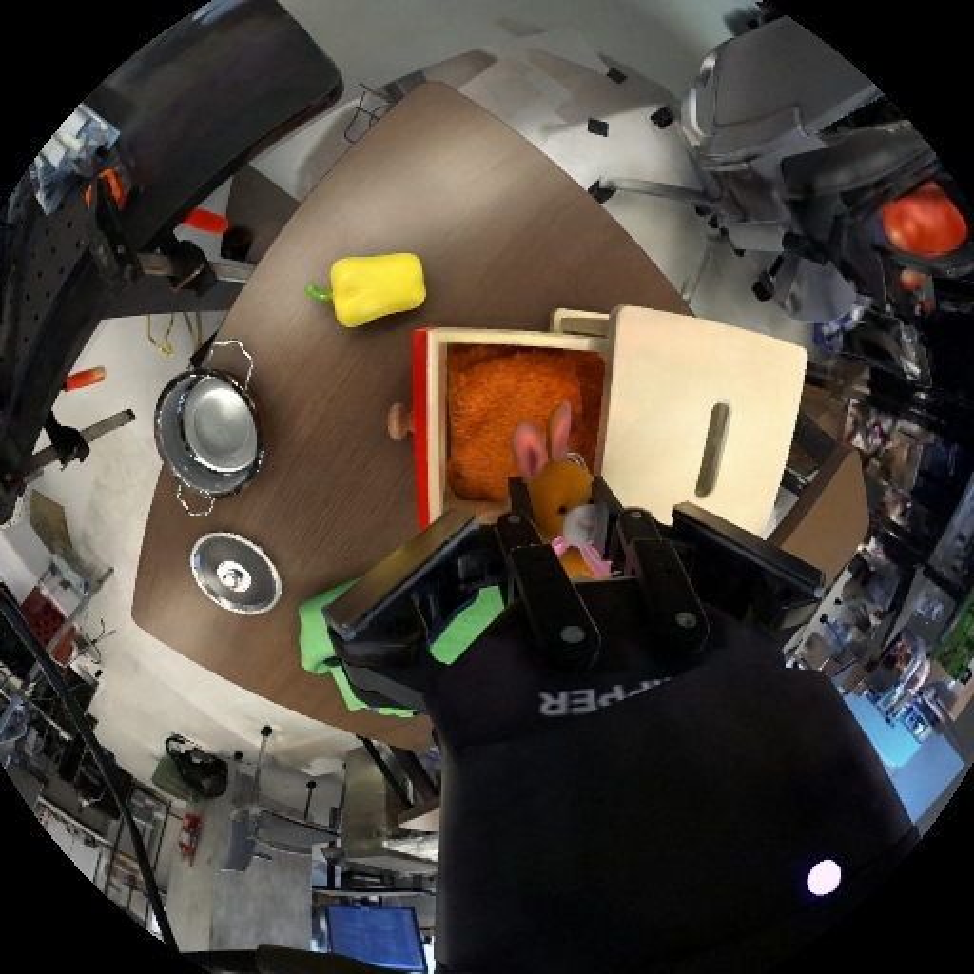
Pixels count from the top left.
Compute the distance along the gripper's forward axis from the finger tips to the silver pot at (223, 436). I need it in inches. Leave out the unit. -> 3.6
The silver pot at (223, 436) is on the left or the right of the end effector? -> left
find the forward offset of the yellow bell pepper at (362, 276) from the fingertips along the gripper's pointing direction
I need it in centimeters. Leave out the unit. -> 7.0
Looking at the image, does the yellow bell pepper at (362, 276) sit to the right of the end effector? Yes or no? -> no
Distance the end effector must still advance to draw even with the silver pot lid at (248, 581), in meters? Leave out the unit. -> 0.090
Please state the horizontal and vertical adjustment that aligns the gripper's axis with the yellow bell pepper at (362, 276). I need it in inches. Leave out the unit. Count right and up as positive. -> [-4.0, 4.1]
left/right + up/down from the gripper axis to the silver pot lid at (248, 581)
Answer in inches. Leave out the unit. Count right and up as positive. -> [-10.0, -5.2]
